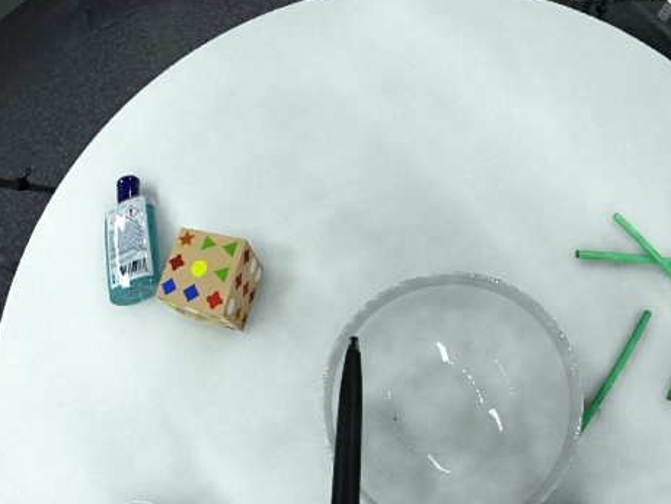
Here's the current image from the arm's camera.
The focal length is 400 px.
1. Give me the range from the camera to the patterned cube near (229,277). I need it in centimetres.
The depth is 25.5 centimetres.
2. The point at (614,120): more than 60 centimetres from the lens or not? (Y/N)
N.
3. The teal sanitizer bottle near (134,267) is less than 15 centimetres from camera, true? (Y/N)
N.
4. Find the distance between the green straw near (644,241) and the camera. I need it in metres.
Estimated at 0.292 metres.
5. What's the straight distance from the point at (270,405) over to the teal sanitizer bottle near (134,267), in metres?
The distance is about 0.150 metres.
